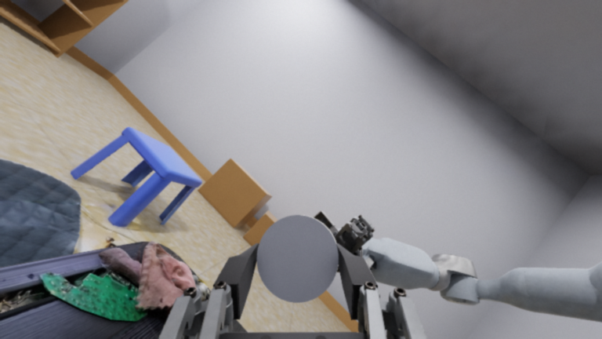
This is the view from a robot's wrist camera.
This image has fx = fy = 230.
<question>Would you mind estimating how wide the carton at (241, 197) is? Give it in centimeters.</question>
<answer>49.3 cm.</answer>
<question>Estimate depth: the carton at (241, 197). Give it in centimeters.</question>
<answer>188.7 cm.</answer>
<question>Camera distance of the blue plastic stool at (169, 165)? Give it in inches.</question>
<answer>35.0 in.</answer>
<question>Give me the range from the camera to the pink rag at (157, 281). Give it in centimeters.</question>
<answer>32.0 cm.</answer>
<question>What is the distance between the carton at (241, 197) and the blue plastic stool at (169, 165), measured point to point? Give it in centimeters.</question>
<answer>102.9 cm.</answer>
